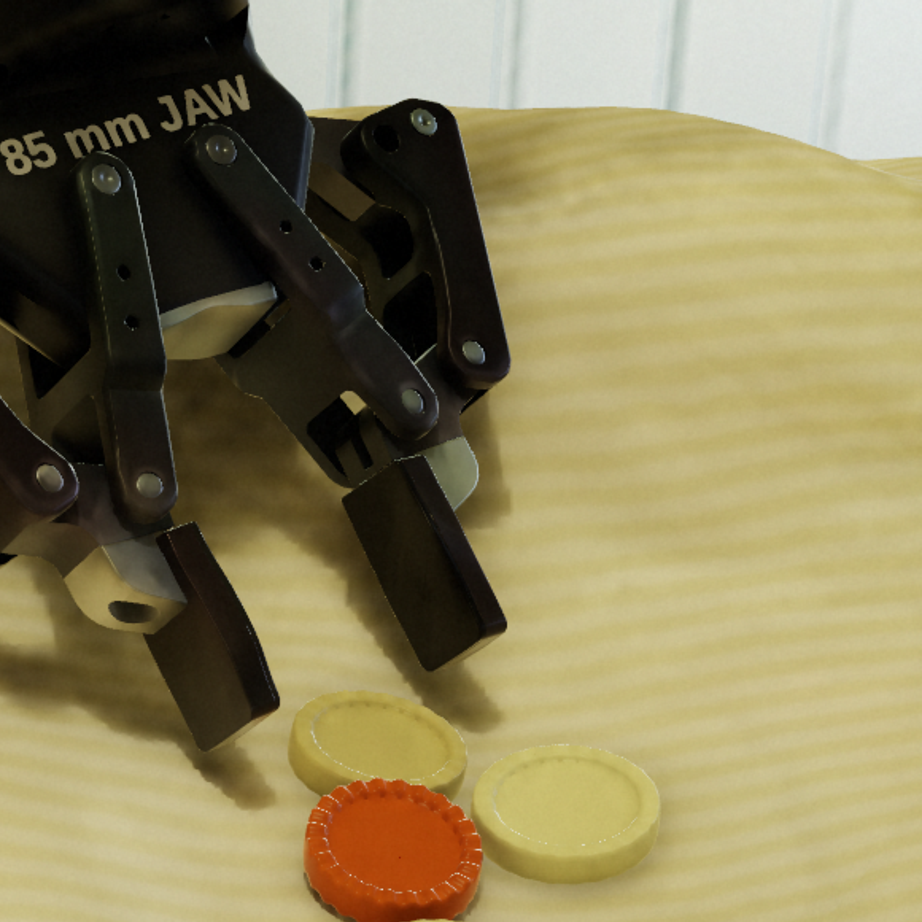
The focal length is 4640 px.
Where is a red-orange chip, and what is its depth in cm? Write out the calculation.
Location: (366, 852)
Endpoints: (303, 860), (481, 844)
Size in the image = √((481 - 303)² + (860 - 844)²) = 179 px
Real size ≈ 3.2 cm
Distance from the camera = focal length × real size / size in the image = 4640 × 3.2 / 179 = 82.9 cm
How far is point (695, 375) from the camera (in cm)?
89.5
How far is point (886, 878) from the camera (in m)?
0.813
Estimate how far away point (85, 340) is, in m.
0.828
